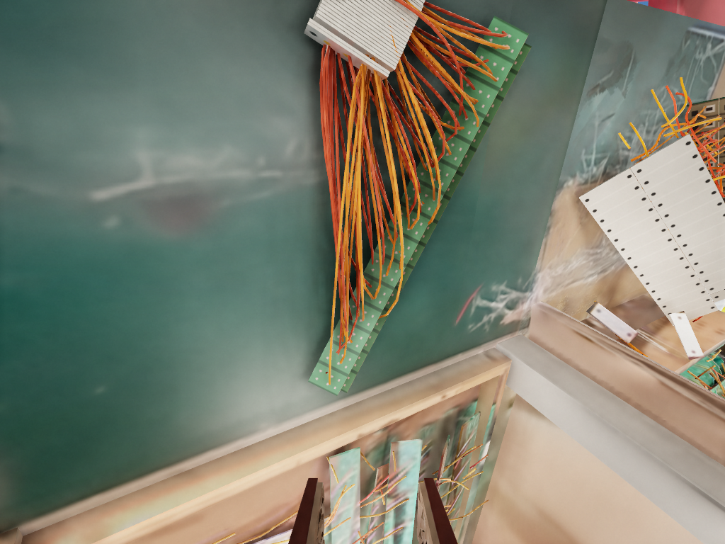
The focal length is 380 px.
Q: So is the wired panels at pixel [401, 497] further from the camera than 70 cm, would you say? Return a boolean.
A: false
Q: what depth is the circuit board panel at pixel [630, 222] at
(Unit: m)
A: About 0.372 m.
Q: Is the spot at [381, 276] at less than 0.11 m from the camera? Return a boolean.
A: false
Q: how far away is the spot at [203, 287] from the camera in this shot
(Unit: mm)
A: I'd say 220 mm.
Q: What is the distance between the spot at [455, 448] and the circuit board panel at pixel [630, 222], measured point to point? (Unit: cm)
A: Straight line: 30.6 cm.
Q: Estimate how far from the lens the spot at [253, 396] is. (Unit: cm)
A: 27.0 cm.
